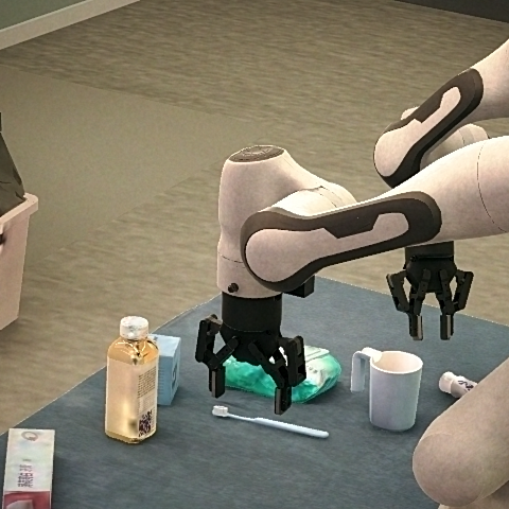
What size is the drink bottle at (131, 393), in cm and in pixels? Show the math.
Actual size ≈ 15.7 cm
Edges: (130, 443), (133, 339)
Size in pixels = √((133 - 130)² + (443 - 339)²) = 104 px
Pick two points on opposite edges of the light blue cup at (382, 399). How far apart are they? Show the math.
Actual size ≈ 11.9 cm
Edges: (378, 428), (389, 351)
Size in pixels = √((389 - 378)² + (428 - 351)²) = 78 px
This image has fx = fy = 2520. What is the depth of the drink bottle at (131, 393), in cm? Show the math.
Distance = focal length × actual size / size in pixels = 2520 × 15.7 / 104 = 380.4 cm
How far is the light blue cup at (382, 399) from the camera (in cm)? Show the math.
Distance = focal length × actual size / size in pixels = 2520 × 11.9 / 78 = 384.5 cm
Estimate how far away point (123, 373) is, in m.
3.667
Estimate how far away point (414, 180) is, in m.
2.891
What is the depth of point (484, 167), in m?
2.858
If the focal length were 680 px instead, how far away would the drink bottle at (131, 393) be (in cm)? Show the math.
Distance = focal length × actual size / size in pixels = 680 × 15.7 / 104 = 102.7 cm
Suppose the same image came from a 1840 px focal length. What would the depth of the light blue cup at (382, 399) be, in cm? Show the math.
Distance = focal length × actual size / size in pixels = 1840 × 11.9 / 78 = 280.7 cm
